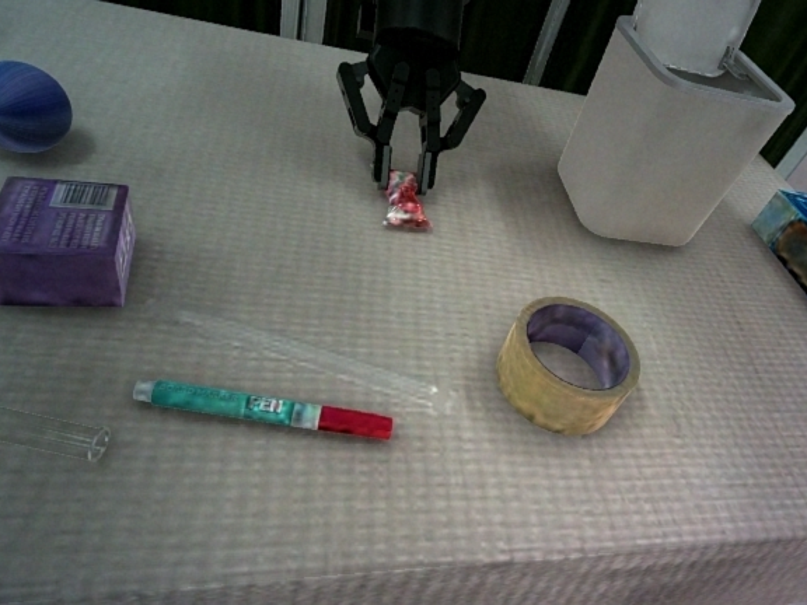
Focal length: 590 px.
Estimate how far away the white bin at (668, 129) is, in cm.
53.8
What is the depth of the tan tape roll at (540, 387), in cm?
38.6
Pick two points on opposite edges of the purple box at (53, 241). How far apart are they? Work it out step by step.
True span ~ 8.2 cm
Edge pixels: (49, 306), (58, 179)
Span in the image = sqrt((58 - 49)**2 + (306 - 179)**2) = 127 px
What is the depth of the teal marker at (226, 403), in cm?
32.2
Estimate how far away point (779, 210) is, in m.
0.657
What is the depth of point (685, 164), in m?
0.527
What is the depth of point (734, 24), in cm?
56.3
